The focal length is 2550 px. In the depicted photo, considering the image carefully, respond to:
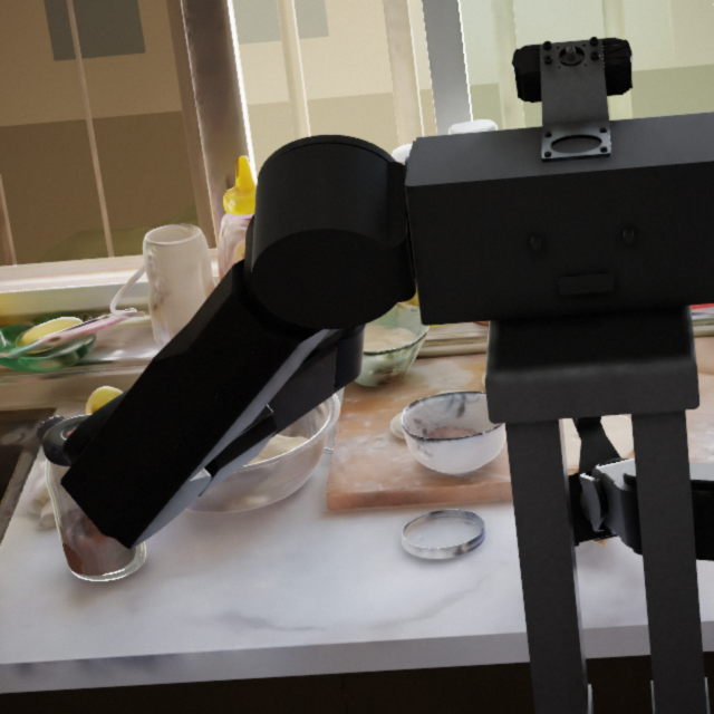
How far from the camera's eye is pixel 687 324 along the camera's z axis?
192.2 centimetres

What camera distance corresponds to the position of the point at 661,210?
1.920 metres

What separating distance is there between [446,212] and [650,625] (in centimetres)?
35.7

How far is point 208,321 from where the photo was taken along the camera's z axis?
207.1 cm

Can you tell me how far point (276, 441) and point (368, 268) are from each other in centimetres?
79.8

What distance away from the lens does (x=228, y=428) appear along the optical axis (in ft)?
6.994

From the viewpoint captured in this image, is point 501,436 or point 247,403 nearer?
point 247,403

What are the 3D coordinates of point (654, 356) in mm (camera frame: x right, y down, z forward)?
(219, 0, 1877)

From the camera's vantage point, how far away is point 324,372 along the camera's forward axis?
2.370 m

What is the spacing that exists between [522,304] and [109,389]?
104.7cm

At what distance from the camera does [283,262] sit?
1.970m

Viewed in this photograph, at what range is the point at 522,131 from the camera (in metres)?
2.007

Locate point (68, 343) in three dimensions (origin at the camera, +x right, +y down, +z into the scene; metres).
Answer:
(-0.342, -0.017, 3.027)

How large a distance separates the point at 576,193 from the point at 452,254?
0.106 m

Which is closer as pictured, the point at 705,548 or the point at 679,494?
the point at 679,494

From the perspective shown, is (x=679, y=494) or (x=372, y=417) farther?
(x=372, y=417)

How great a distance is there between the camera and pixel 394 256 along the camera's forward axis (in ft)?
6.438
